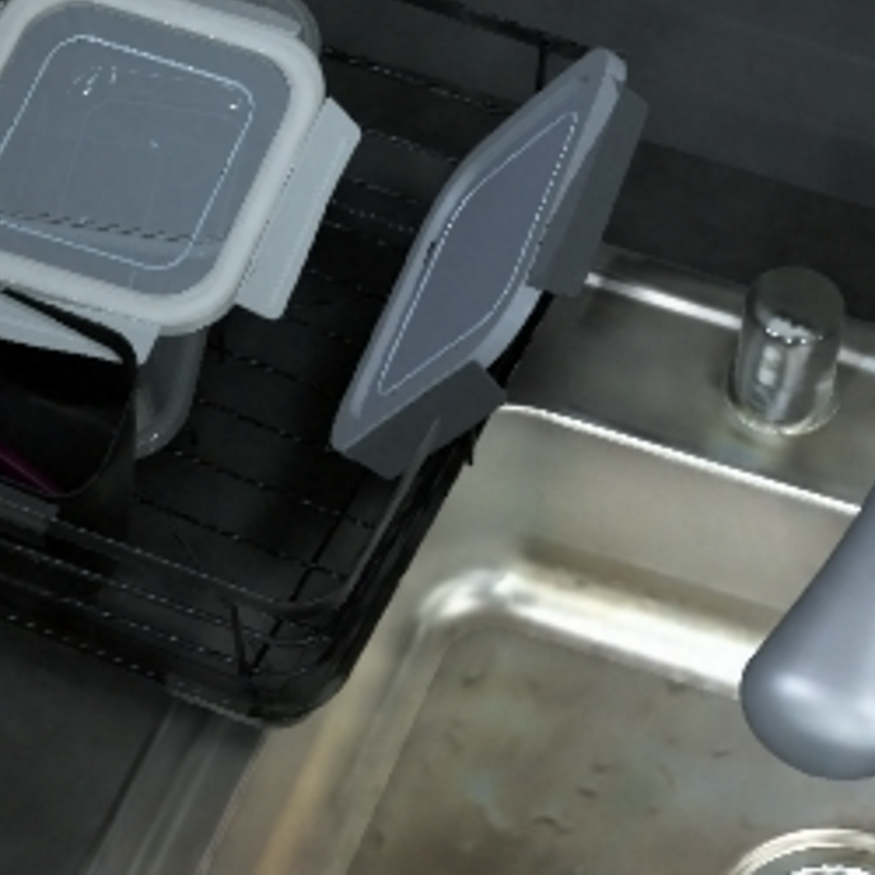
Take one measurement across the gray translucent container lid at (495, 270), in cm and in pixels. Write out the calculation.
Physical size: about 18.9 cm
Endpoints: (392, 479), (606, 49)
Apparent size = sqrt((606 - 392)^2 + (479 - 49)^2) = 480 px
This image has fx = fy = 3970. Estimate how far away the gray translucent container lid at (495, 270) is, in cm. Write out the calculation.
Depth = focal length * physical size / apparent size = 3970 * 18.9 / 480 = 156.3 cm
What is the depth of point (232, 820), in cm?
155.2
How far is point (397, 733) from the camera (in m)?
1.724
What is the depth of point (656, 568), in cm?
175.1
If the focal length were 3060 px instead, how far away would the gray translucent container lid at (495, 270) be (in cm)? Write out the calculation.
Depth = focal length * physical size / apparent size = 3060 * 18.9 / 480 = 120.5 cm
